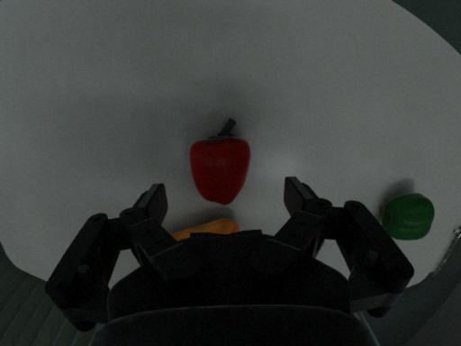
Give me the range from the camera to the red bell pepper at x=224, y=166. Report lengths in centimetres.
It's 18.9 cm away.
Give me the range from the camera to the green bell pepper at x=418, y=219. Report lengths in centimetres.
It's 22.2 cm away.
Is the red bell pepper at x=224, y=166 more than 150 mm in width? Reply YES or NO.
NO
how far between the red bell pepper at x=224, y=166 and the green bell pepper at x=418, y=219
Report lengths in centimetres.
approx 29.1 cm
